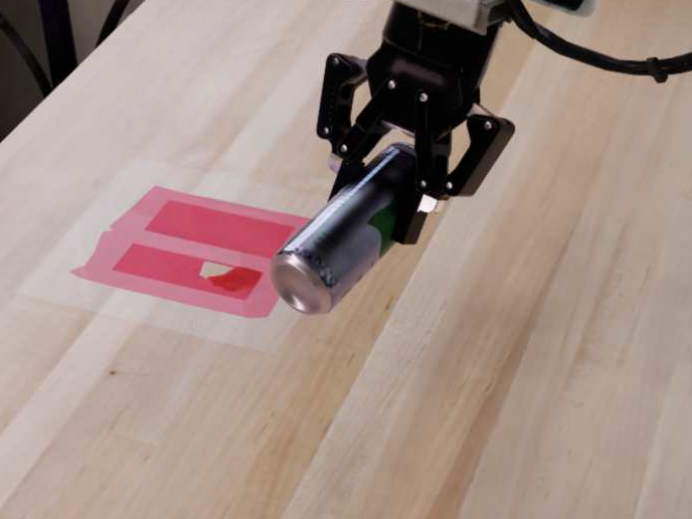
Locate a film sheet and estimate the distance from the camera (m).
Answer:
[133,263], 1.129 m

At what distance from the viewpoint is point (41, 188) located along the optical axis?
3.979ft

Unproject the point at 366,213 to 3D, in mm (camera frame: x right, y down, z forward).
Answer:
(14, -30, 985)

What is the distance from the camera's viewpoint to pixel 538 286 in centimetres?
110.3

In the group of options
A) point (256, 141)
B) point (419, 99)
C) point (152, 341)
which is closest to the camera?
point (419, 99)

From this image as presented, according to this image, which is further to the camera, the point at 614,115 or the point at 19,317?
the point at 614,115

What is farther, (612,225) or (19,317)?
(612,225)

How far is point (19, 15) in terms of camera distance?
2132 millimetres

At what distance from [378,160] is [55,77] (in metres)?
0.912

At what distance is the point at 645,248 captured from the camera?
113.9cm

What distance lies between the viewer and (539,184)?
1211 millimetres

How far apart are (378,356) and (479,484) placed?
0.137 meters

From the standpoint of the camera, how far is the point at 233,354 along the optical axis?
3.424 feet

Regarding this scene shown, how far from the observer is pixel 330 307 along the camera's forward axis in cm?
97.0

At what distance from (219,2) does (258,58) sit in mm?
124

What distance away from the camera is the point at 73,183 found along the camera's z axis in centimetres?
121.8

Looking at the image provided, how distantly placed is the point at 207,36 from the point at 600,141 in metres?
0.397

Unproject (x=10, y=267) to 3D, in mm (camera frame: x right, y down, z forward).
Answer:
(-254, 6, 1127)
